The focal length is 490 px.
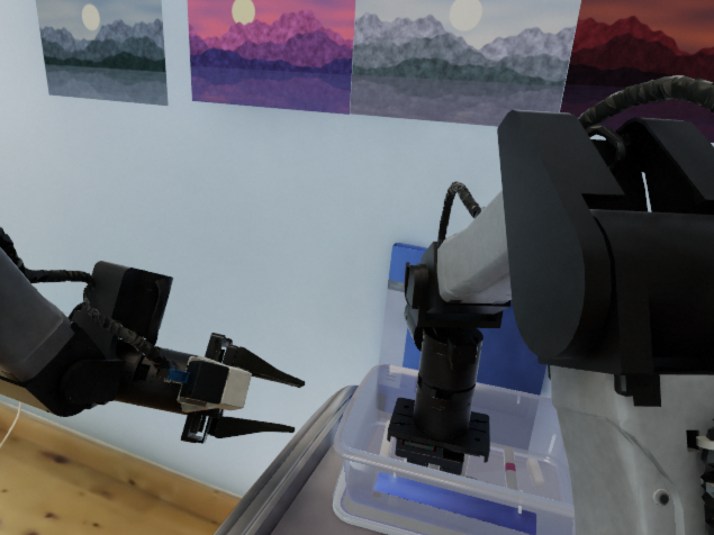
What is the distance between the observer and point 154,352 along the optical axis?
1.215 ft

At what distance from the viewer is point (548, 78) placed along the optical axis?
58.3 cm

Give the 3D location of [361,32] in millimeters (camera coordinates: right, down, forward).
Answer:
(6, -312, 649)

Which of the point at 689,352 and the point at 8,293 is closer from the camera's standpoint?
the point at 689,352

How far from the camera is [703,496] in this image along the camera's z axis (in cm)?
16.9

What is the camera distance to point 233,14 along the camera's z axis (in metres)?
0.709

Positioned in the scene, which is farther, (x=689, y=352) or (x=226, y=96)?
(x=226, y=96)

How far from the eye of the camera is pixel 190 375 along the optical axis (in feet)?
1.276

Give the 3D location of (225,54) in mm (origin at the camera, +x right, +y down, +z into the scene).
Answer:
(-197, -319, 733)

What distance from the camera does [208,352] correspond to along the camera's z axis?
0.463 meters

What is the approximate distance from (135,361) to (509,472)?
0.428 meters

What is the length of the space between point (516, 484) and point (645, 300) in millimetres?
452

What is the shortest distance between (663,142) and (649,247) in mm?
78

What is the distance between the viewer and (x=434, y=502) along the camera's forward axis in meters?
0.469

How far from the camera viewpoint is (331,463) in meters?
0.605

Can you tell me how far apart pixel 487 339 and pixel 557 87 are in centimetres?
33.9
